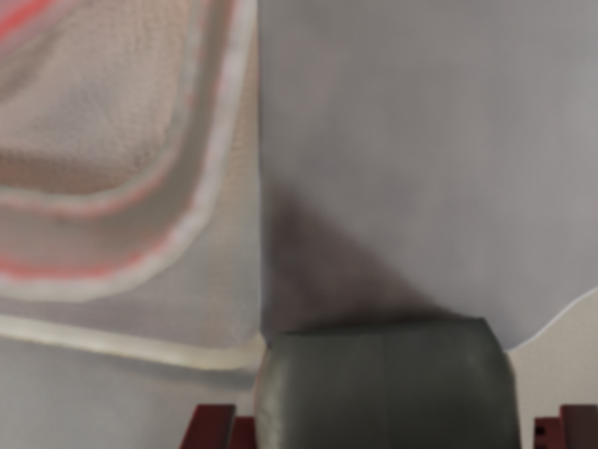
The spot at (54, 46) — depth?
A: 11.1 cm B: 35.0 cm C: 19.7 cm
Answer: B
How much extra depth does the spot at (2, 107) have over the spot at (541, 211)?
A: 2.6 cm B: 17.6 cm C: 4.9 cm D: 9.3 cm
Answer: B
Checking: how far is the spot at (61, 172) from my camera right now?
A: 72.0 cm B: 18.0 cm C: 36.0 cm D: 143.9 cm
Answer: C
